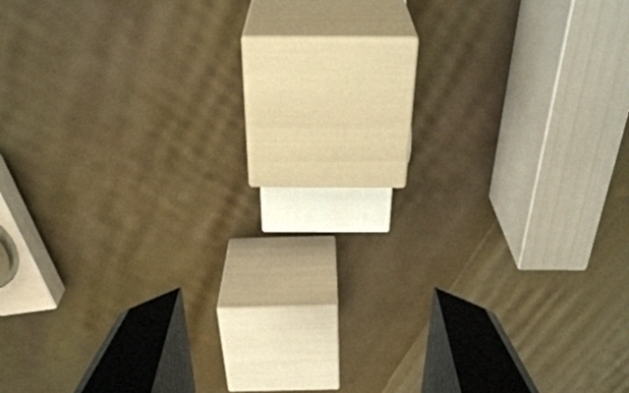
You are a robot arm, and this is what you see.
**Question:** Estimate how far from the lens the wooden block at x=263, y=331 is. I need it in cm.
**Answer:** 16.2 centimetres

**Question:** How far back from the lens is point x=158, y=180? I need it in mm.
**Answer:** 172 millimetres

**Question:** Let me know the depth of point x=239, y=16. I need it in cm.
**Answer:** 15.0 centimetres

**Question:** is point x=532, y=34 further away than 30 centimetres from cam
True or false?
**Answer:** False

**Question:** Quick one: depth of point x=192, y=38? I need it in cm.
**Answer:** 15.2 centimetres

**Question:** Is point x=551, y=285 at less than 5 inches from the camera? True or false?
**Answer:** False

